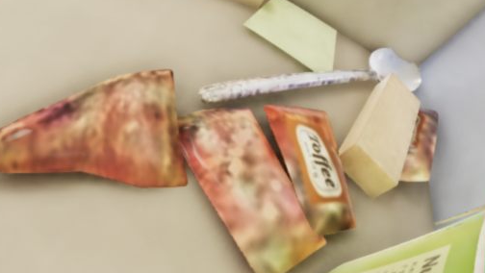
[request] What's the real length of the red wrapper at <260, 209>, longest dimension?
[reply] 5.9 centimetres
